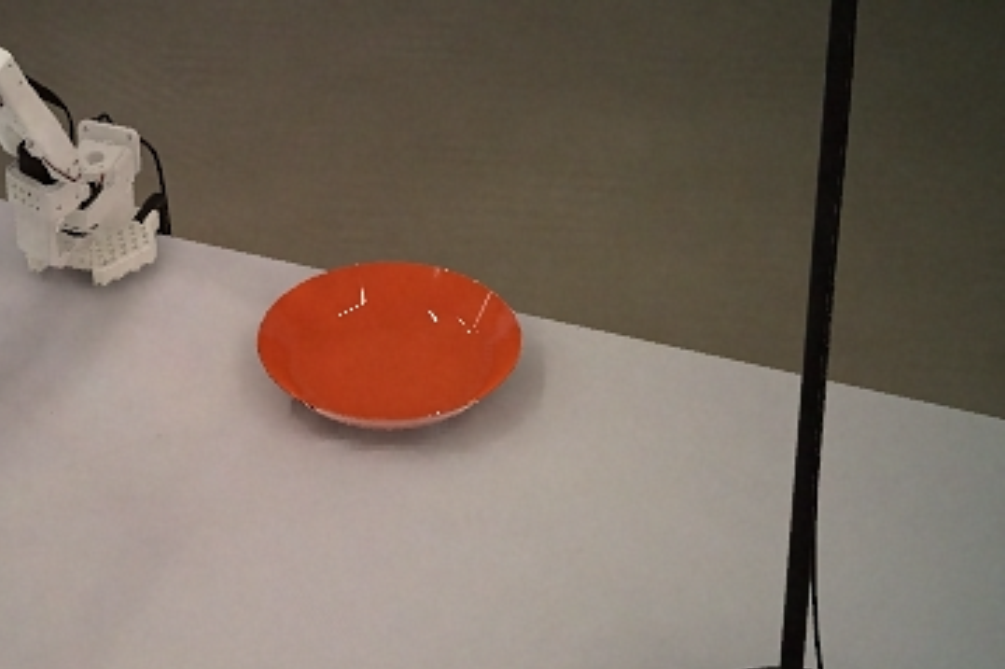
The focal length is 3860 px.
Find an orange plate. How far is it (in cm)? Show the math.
Location: (454, 342)
Opposite edges: (258, 345), (520, 345)
Apparent size = 520 - 258 = 262 px
Actual size: about 19.8 cm
Distance = focal length * actual size / apparent size = 3860 * 19.8 / 262 = 291.7 cm
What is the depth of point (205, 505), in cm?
280.5
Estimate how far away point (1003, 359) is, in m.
4.115
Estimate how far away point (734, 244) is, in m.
4.292
